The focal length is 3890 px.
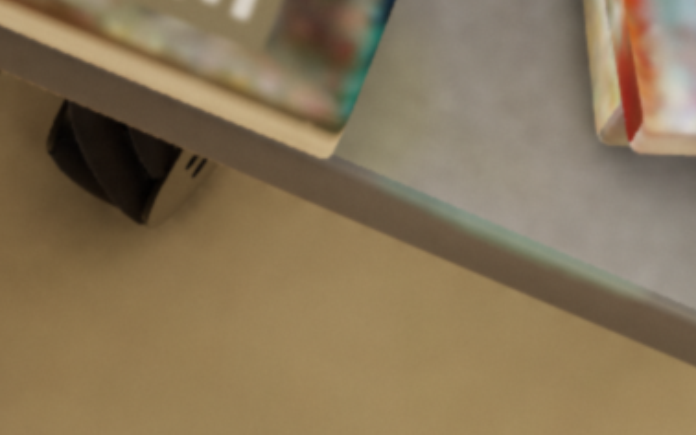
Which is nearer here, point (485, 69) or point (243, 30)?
point (243, 30)

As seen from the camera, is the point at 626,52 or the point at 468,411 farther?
the point at 468,411

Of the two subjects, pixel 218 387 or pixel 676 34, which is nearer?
pixel 676 34

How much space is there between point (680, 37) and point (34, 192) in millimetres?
886

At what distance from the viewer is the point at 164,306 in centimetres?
200.0

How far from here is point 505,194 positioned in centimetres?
117.1

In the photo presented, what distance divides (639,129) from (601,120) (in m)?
0.034

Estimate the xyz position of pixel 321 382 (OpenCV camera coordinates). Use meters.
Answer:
(-0.014, 0.085, 2.001)

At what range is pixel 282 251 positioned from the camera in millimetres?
2035

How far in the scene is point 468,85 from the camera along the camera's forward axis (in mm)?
1187

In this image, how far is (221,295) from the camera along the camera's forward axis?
2.012 meters

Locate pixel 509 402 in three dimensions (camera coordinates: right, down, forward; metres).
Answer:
(0.084, 0.096, 2.024)

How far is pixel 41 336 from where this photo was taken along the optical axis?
197.3cm

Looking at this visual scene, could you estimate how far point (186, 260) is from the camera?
201.7cm

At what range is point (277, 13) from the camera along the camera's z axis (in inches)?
44.19

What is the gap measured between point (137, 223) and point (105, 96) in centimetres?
85.5

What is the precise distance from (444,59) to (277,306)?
2.741ft
